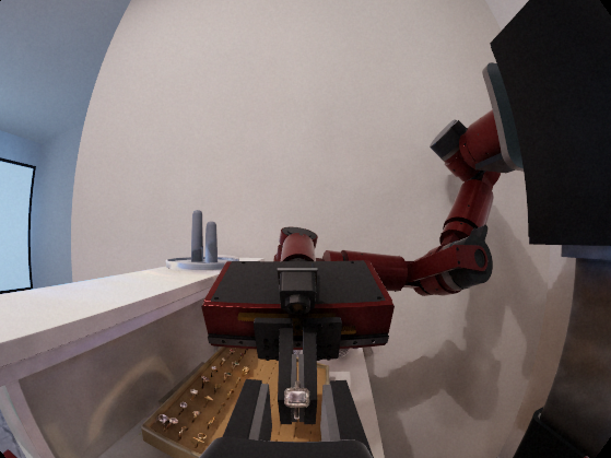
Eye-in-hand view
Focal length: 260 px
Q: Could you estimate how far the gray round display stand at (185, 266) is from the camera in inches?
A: 16.1 inches
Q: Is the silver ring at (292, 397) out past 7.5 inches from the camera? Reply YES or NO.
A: NO
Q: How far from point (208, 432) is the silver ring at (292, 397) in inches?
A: 8.6 inches
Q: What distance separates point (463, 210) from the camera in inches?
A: 16.9 inches
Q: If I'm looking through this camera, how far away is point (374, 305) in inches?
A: 7.3 inches
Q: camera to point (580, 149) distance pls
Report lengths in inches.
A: 6.1 inches
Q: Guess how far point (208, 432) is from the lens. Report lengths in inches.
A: 8.5 inches
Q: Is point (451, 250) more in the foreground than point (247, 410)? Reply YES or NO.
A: NO
